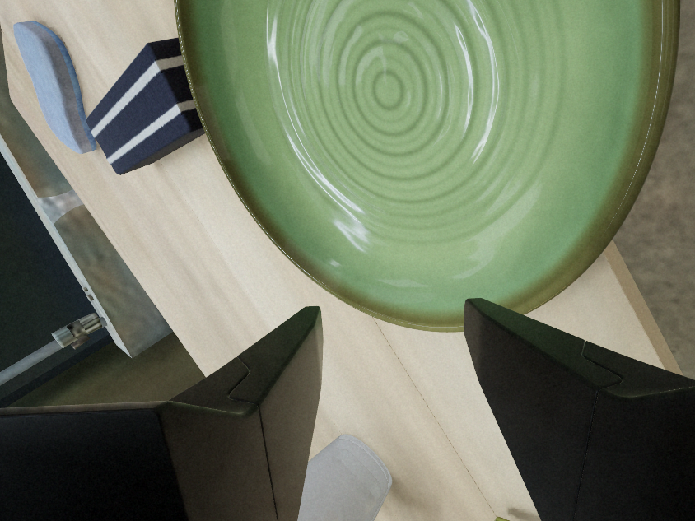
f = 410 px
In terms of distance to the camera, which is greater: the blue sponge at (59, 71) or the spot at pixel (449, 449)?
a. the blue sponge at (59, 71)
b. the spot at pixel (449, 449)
a

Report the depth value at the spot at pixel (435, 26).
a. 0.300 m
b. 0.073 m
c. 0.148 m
c

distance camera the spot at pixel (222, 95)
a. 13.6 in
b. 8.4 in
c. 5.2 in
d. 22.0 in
b

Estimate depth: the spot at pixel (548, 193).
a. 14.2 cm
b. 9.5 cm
a

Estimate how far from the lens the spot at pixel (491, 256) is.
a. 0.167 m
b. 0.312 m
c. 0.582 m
a

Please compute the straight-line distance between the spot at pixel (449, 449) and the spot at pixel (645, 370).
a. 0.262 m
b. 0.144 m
a

